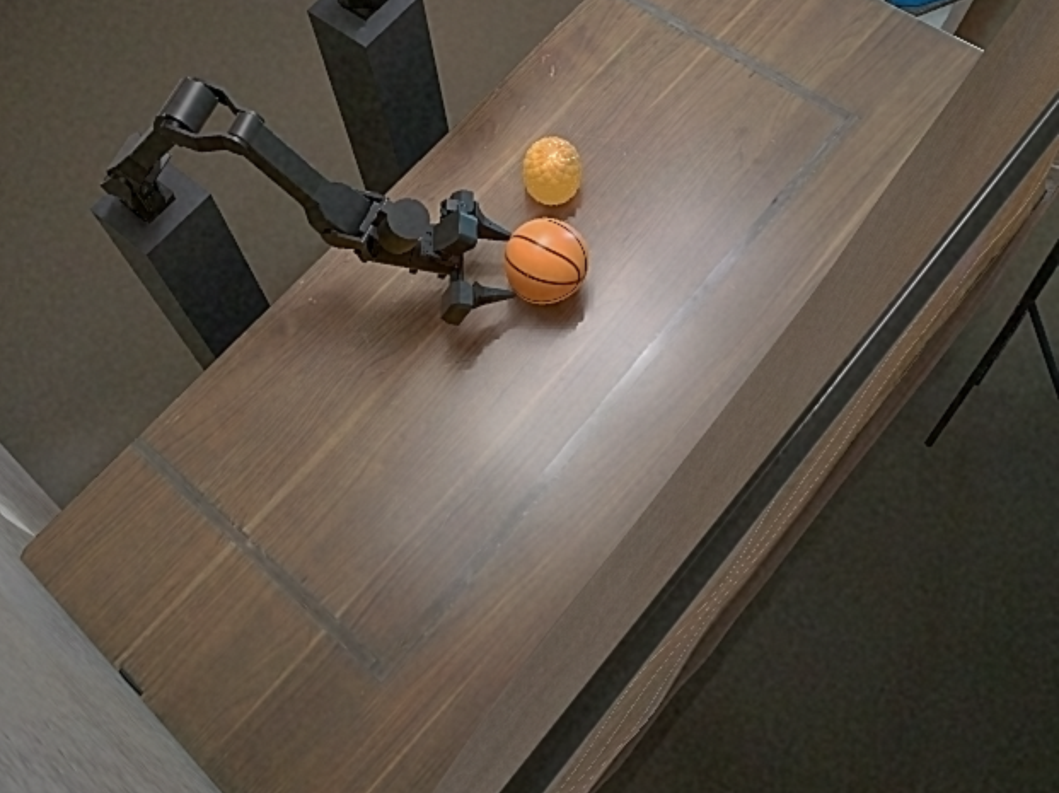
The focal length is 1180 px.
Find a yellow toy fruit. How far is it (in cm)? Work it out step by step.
Pixel: (549, 174)
Opposite edges: (551, 138), (551, 204)
Size in pixels = 204 - 138 = 66 px
Actual size ≈ 9.8 cm
Distance from the camera = focal length · actual size / size in pixels = 1180 · 9.8 / 66 = 175.2 cm
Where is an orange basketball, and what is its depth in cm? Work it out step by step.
Pixel: (532, 266)
Opposite edges: (546, 218), (546, 303)
Size in pixels = 303 - 218 = 85 px
Actual size ≈ 11.5 cm
Distance from the camera = focal length · actual size / size in pixels = 1180 · 11.5 / 85 = 159.6 cm
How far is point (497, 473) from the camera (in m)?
1.561
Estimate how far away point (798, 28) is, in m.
1.838
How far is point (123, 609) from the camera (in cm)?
154.8
